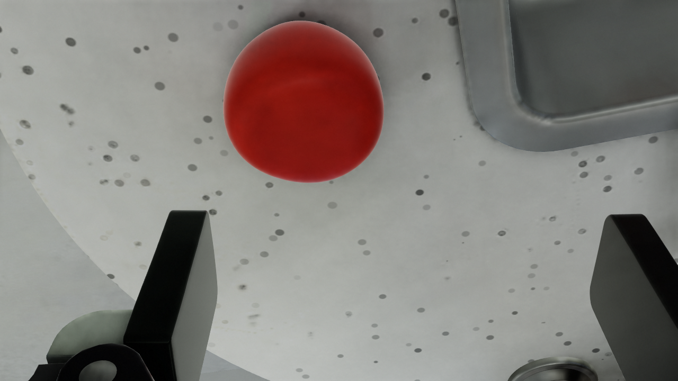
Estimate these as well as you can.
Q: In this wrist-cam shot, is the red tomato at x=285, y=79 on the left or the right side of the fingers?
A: left
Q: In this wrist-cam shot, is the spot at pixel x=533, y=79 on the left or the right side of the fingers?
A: right
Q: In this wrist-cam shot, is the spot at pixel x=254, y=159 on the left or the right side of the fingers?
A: left
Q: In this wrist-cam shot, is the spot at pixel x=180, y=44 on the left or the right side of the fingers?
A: left
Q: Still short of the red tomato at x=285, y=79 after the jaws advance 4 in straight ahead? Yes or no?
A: no
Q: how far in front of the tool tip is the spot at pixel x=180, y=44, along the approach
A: 3.7 in
